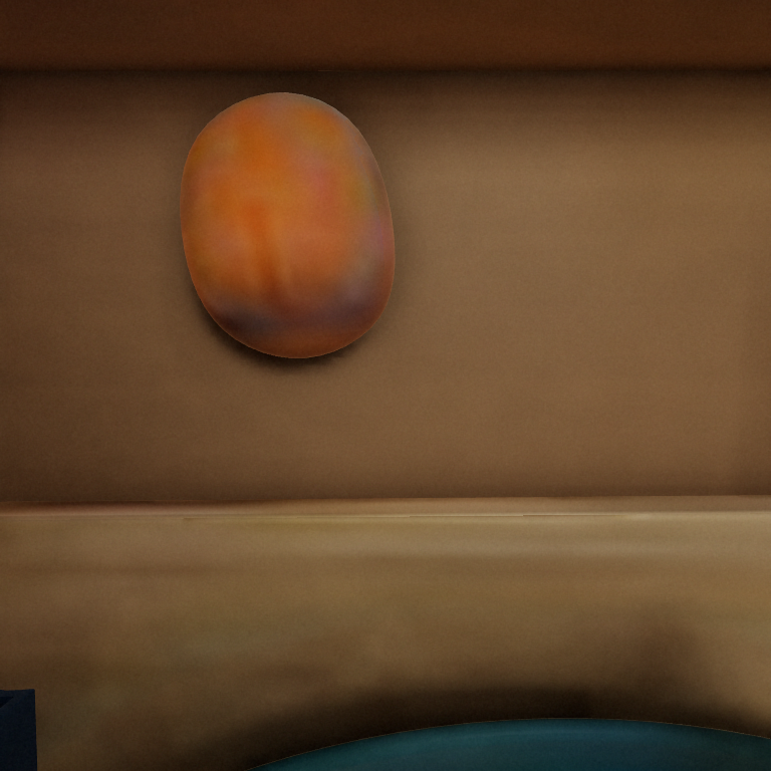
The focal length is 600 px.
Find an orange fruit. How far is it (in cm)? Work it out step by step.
Pixel: (274, 216)
Edge pixels: (266, 93), (307, 358)
Size in pixels = √((307 − 266)² + (358 − 93)²) = 268 px
Actual size ≈ 7.0 cm
Depth = focal length × actual size ÷ size in pixels = 600 × 7.0 ÷ 268 = 15.7 cm
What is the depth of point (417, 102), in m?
0.192
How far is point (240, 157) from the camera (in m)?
0.149
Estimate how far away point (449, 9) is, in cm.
15.3
